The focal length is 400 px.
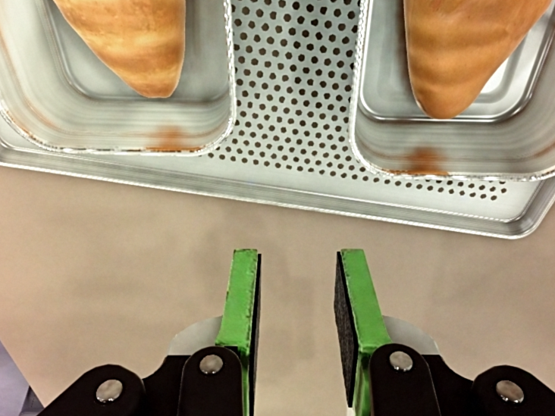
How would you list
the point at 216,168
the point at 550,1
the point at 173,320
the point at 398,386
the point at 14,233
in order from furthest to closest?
the point at 173,320 > the point at 14,233 > the point at 216,168 > the point at 550,1 > the point at 398,386

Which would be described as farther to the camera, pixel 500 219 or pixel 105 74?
pixel 500 219

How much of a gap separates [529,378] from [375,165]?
0.16 m

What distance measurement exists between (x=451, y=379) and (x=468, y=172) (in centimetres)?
16.8

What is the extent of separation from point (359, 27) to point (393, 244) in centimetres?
19.6

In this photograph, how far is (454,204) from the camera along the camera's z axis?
30.5 centimetres

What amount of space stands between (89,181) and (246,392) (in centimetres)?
27.5

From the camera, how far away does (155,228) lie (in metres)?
0.34

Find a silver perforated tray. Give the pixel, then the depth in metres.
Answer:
(242, 181), 0.303 metres

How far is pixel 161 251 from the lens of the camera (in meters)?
0.35

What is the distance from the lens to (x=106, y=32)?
0.673ft

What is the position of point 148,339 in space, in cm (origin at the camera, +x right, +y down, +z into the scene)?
(-13.5, 13.8, 42.3)

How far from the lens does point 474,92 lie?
223mm

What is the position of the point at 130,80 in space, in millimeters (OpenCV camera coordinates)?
(-83, -72, 230)

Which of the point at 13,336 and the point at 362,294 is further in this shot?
the point at 13,336

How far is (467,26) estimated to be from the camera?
0.19m

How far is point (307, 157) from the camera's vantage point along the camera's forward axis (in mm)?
289

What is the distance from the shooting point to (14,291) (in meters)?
0.39
